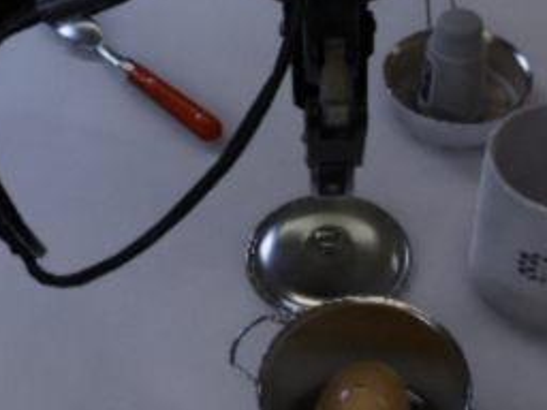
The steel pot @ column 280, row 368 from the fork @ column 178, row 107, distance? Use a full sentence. distance from the steel pot @ column 280, row 368 to the fork @ column 178, row 107 is roughly 0.237 meters
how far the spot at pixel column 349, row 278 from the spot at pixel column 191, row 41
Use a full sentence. The spot at pixel column 349, row 278 and the spot at pixel column 191, row 41 sit about 0.249 meters from each other.
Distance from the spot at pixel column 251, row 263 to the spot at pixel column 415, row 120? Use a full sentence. The distance from the spot at pixel column 415, row 120 to the spot at pixel column 251, row 263 is 0.146 meters.
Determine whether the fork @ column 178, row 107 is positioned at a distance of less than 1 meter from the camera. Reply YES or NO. YES
